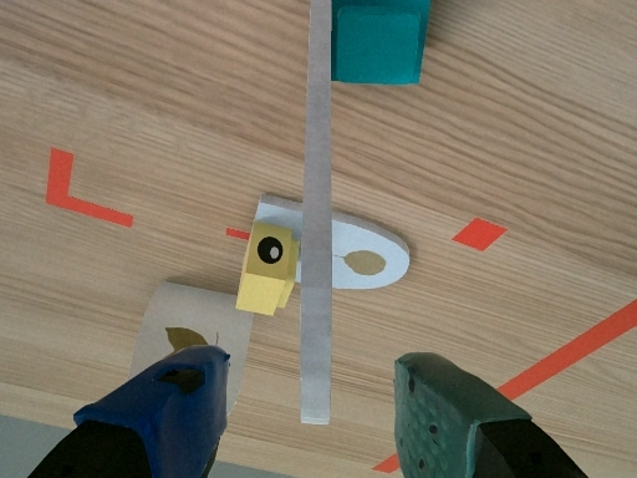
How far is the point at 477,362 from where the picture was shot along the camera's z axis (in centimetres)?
40.3

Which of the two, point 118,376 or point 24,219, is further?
point 118,376

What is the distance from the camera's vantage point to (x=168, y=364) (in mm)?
99

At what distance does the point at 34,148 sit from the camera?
0.280 meters

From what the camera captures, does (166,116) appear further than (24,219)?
No

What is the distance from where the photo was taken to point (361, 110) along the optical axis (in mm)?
250

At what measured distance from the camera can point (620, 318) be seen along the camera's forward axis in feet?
1.150

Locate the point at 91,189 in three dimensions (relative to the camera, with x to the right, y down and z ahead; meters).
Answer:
(-0.112, -0.024, 0.299)

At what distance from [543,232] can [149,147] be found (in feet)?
0.629

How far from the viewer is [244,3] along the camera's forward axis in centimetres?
21.7

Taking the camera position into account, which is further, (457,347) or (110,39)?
(457,347)

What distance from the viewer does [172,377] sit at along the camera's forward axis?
9.6cm

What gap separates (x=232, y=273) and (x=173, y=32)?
151 mm

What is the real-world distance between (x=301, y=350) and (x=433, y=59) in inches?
6.00

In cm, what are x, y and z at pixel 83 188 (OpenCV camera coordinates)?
(-11.5, -2.5, 29.9)

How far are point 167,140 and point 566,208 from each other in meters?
0.186

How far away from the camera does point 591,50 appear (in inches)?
8.70
